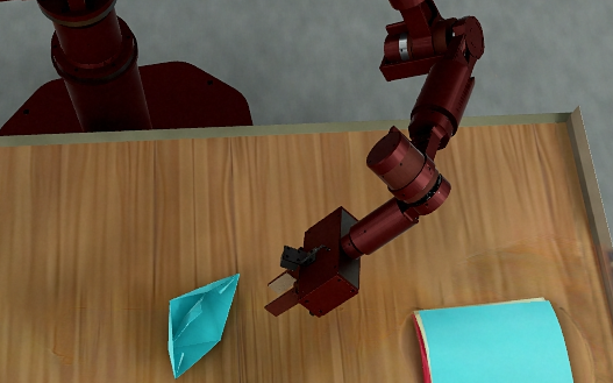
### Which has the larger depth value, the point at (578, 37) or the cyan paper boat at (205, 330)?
The point at (578, 37), it's more distant.

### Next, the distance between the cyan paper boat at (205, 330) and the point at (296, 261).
Around 0.24 m, point to point.

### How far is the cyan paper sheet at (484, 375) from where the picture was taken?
1.36 m from the camera.

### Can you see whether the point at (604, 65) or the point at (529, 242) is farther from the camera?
The farther one is the point at (604, 65).

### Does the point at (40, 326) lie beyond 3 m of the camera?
no

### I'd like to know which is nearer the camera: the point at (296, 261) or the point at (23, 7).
The point at (296, 261), I think.

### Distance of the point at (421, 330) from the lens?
Roughly 1.39 m from the viewpoint.

